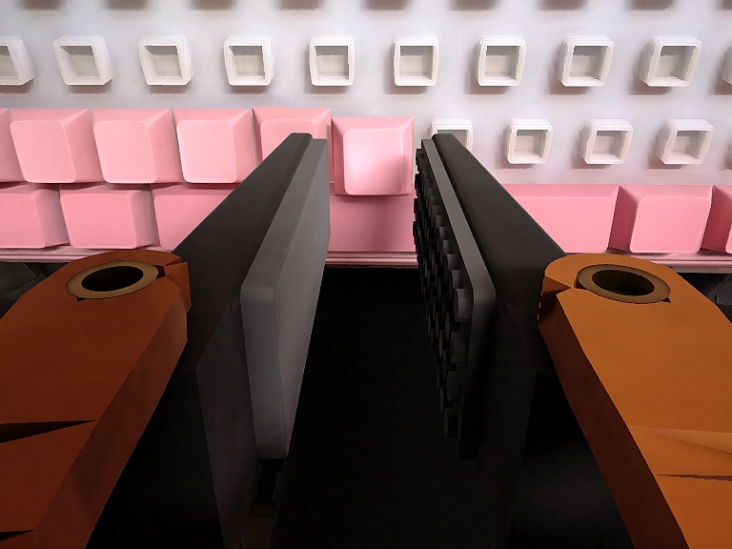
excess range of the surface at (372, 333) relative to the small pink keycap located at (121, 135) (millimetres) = 292
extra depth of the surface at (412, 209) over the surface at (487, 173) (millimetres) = 56
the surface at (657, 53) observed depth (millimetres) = 121
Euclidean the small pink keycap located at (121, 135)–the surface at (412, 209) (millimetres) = 69
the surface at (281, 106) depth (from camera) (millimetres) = 135
